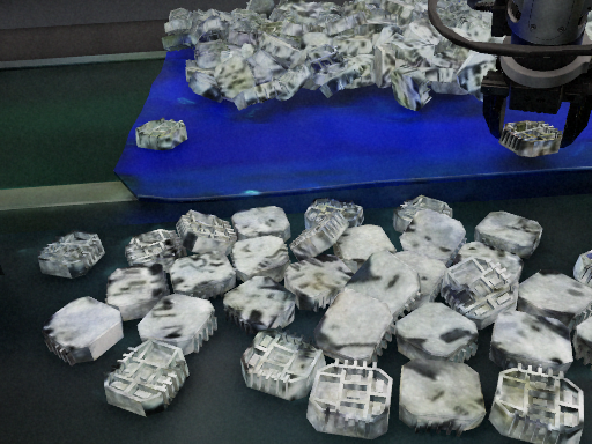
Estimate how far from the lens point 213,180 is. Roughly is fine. around 52 cm
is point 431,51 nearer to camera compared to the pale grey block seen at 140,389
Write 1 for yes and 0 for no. 0
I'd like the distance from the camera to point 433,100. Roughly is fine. around 66 cm
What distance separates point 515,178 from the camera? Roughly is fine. around 52 cm
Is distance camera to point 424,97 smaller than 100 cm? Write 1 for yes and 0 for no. 1
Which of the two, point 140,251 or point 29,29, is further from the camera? point 29,29
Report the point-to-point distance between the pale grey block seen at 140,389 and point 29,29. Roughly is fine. around 109 cm
